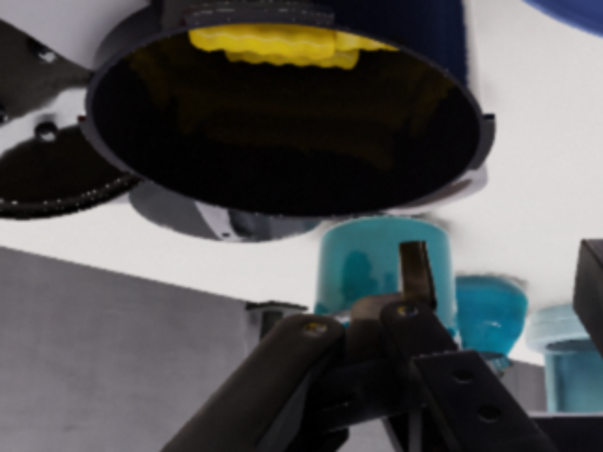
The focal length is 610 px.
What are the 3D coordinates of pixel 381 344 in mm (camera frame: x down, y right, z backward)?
(24, 16, -120)

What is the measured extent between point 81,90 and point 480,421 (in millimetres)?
225

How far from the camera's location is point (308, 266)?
1.903ft

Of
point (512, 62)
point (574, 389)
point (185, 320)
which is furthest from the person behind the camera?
point (185, 320)

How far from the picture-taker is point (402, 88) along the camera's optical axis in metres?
0.24

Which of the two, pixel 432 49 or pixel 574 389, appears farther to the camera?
pixel 574 389

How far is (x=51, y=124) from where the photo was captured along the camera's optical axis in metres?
0.26

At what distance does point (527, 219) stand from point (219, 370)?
57.9 cm

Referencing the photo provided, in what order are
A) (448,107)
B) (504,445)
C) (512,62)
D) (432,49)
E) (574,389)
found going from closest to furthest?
(504,445) → (432,49) → (448,107) → (512,62) → (574,389)

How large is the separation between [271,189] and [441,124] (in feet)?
0.23

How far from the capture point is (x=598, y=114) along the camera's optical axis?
31.1cm

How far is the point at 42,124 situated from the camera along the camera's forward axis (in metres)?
0.26

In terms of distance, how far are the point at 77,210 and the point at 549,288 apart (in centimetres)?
49.7

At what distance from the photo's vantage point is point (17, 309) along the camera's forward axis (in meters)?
0.76

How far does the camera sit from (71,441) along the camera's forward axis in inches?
30.81

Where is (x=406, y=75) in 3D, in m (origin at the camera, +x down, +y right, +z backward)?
(-0.057, 0.041, -0.237)

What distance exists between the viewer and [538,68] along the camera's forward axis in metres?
0.28

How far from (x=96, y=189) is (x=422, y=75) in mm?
161

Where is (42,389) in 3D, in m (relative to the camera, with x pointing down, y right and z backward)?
(0.198, -0.308, -0.764)

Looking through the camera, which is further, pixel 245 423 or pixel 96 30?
pixel 96 30

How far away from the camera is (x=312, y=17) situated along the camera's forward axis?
0.437 ft

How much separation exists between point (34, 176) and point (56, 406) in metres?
0.59
